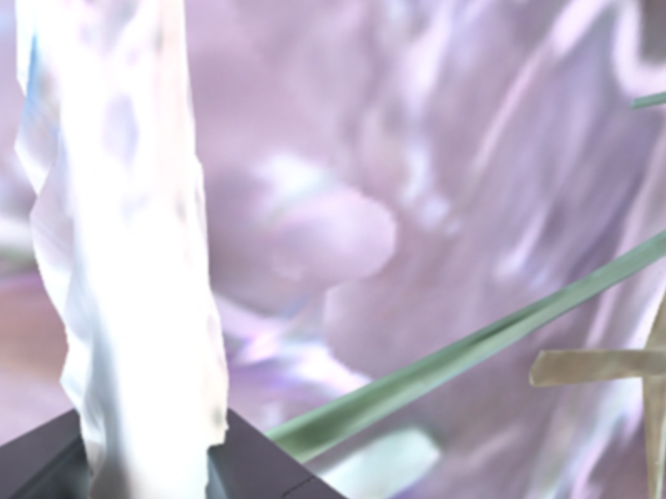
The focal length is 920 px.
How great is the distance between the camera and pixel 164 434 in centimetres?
10.6

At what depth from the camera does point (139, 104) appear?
0.09 metres

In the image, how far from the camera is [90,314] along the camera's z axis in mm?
100

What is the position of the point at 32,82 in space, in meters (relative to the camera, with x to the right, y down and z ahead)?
(-0.029, -0.016, 0.088)

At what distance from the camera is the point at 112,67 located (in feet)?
0.28

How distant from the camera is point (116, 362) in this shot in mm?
101

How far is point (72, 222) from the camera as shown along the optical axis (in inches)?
3.78

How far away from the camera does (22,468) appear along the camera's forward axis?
0.322ft

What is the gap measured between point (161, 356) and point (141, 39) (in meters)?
0.04

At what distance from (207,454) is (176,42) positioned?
4.9 centimetres

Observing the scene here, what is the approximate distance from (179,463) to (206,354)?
0.044 feet

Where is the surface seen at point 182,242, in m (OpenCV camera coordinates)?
(-0.016, -0.001, 0.099)

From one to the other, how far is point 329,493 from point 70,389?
3.9cm

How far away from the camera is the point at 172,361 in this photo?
10.3 centimetres

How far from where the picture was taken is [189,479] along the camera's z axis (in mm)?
110

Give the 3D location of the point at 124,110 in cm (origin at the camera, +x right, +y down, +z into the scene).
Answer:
(-2.0, -1.4, 8.9)
